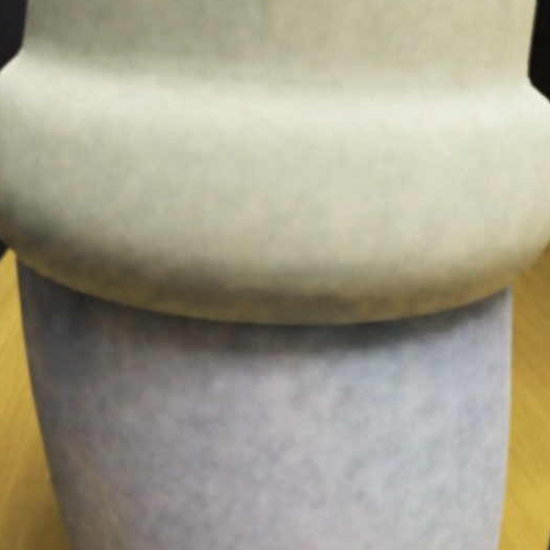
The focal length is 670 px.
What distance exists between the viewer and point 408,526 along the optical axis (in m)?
0.110

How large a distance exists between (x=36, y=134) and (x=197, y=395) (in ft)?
0.151

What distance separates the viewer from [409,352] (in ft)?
0.340

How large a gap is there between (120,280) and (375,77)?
45 mm

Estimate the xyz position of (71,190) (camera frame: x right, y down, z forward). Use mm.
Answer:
(-29, -12, 94)

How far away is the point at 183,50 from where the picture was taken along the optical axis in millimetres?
92

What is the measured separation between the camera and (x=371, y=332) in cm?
10.0

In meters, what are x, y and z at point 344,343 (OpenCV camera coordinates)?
(0.010, 0.010, 0.100)

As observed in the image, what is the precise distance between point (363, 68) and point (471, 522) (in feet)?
0.259

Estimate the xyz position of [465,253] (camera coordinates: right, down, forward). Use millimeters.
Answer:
(26, -3, 95)

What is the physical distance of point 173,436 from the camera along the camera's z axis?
103mm

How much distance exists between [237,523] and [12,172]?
6.5cm

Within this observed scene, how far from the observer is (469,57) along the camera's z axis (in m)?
0.099

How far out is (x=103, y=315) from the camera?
10.3 centimetres

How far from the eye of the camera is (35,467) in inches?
9.21

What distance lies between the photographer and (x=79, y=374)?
10.9 centimetres

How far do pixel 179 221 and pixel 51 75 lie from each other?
0.036m
